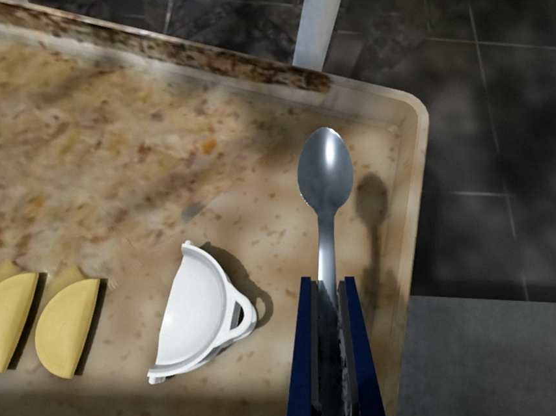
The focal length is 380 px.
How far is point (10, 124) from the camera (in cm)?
29.3
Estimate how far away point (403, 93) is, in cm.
30.0
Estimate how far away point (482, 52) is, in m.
0.94
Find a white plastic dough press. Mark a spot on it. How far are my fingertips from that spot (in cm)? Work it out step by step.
Where the fingertips would meet: at (327, 304), depth ≈ 15.2 cm
White plastic dough press: at (208, 293), depth ≈ 23.6 cm
Ahead = object depth − fingertip depth = 23.6 − 15.2 = 8.4 cm
Right of the fingertips ≈ -6.9 cm
Down from the fingertips ≈ 1.7 cm
Distance = √(ahead² + right² + down²) = √(8.4² + (-6.9)² + 1.7²) = 11.0 cm
